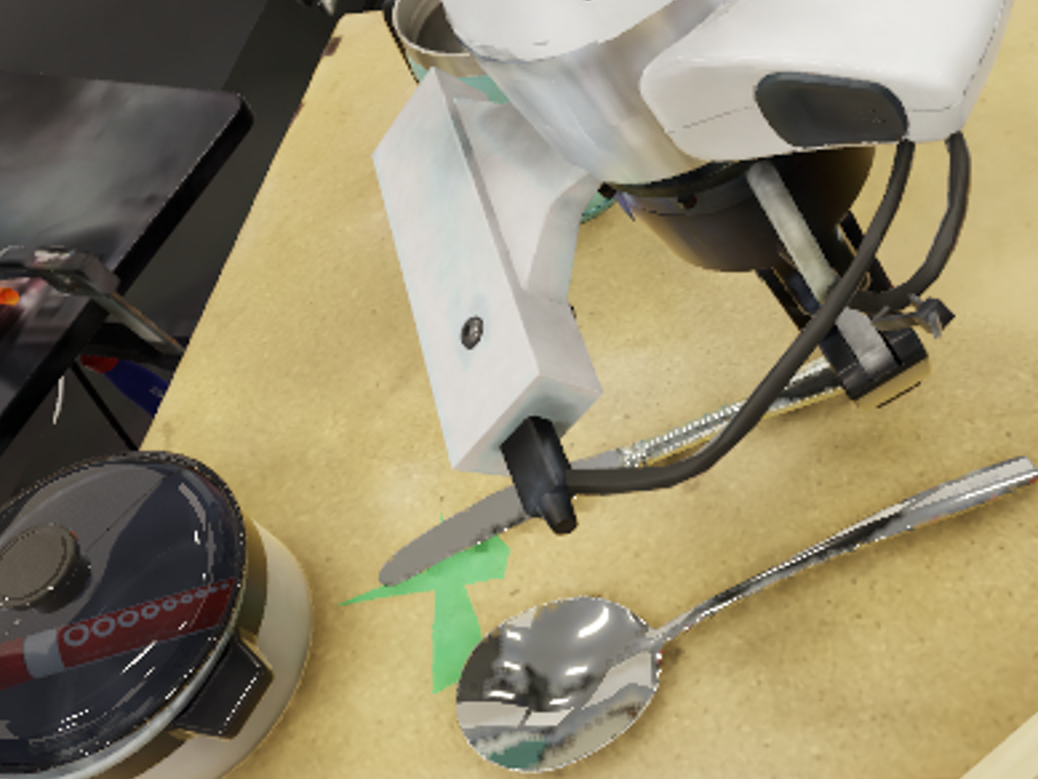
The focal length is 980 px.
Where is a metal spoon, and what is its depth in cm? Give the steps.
Pixel: (535, 708)
Edges: (462, 730), (1000, 461)
Size in pixels = sqrt((1000 - 462)^2 + (730 - 461)^2) = 602 px
Actual size ≈ 22.4 cm
Distance from the camera = focal length * actual size / size in pixels = 980 * 22.4 / 602 = 36.5 cm
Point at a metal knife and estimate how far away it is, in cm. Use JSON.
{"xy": [452, 540], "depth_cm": 41.3}
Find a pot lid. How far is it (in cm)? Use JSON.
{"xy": [132, 564], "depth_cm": 34.5}
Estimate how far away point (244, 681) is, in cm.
33.8
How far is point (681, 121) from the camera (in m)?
0.223
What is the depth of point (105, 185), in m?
0.594
